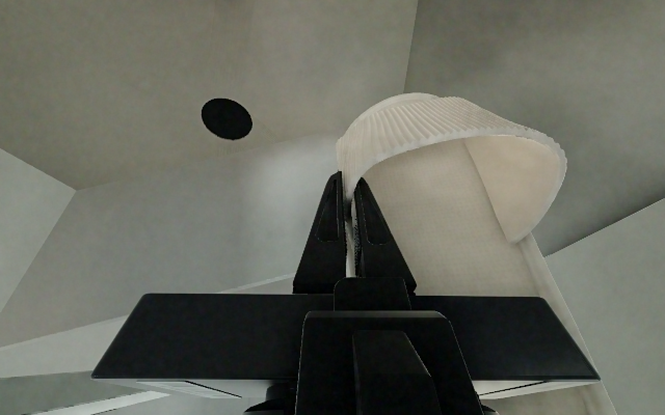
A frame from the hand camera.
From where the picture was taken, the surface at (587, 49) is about one hundred twenty millimetres away.
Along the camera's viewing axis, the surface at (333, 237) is eighty-six millimetres out.
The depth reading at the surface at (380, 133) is one hundred eleven millimetres.
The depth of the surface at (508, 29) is one hundred sixty millimetres.
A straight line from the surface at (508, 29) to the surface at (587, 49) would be sixty-one millimetres long.
